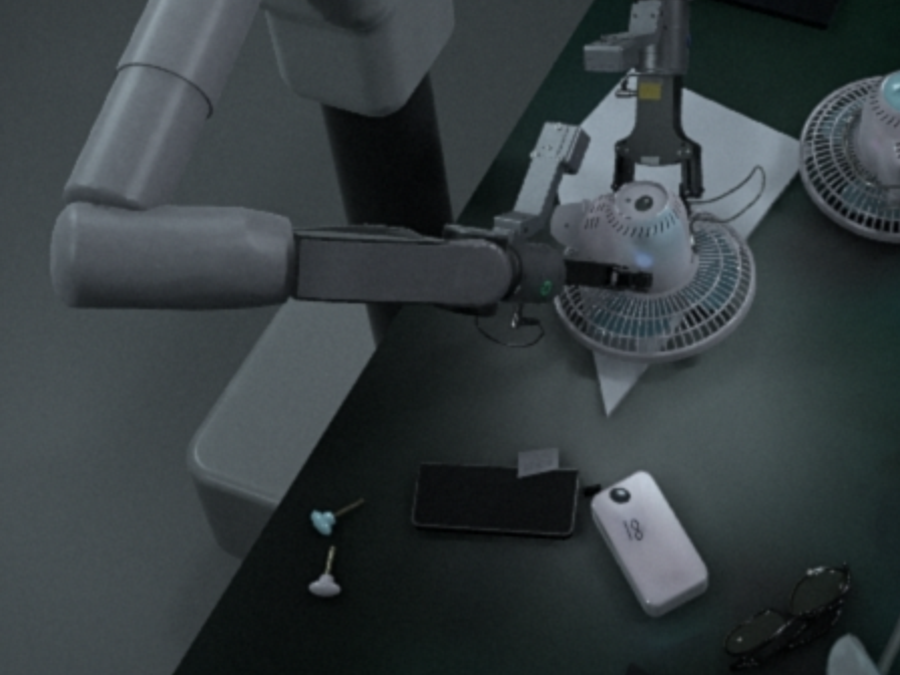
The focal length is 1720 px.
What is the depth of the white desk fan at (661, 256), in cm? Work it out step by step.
True size ≈ 18.4 cm
Edge pixels: (653, 181), (674, 361)
Size in the image = √((674 - 653)² + (361 - 181)²) = 181 px
Distance from the camera = focal length · true size / size in the image = 1720 · 18.4 / 181 = 174.9 cm
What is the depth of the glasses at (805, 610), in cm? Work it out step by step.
True size ≈ 14.2 cm
Edge pixels: (729, 670), (851, 576)
Size in the image = √((851 - 729)² + (670 - 576)²) = 154 px
Distance from the camera = focal length · true size / size in the image = 1720 · 14.2 / 154 = 158.6 cm
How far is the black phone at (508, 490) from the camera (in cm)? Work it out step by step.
True size ≈ 15.9 cm
Edge pixels: (415, 484), (576, 495)
Size in the image = √((576 - 415)² + (495 - 484)²) = 161 px
Distance from the camera = focal length · true size / size in the image = 1720 · 15.9 / 161 = 169.9 cm
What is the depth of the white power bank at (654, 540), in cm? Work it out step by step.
True size ≈ 7.0 cm
Edge pixels: (616, 561), (680, 526)
Size in the image = √((680 - 616)² + (561 - 526)²) = 73 px
Distance from the camera = focal length · true size / size in the image = 1720 · 7.0 / 73 = 164.9 cm
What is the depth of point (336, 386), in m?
2.405
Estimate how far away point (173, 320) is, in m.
2.844
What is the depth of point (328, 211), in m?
2.982
